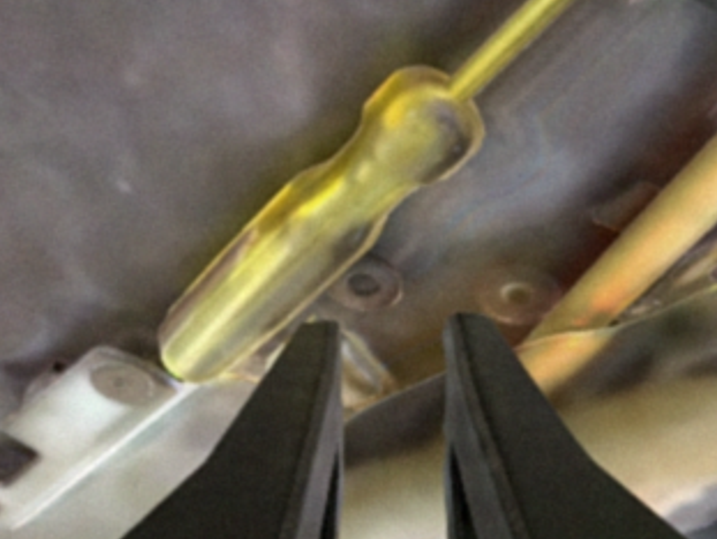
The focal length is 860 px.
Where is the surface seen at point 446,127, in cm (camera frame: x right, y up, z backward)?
(1.2, 2.0, -11.9)

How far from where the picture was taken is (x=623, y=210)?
143 mm

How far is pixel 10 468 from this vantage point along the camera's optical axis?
0.653 feet

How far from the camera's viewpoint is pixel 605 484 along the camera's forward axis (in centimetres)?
6.8

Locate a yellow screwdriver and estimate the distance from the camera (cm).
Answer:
(287,254), 13.5 cm

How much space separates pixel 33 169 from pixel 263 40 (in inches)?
1.88

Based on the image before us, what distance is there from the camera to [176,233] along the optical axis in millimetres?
154

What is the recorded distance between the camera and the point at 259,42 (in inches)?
5.07

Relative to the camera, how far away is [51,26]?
0.129m

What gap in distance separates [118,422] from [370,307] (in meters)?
0.057

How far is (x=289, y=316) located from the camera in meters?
0.145

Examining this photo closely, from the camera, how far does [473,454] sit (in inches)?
3.06

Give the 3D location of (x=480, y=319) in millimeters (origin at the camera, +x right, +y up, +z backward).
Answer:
(14, -5, -102)

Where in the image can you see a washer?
(381,272)
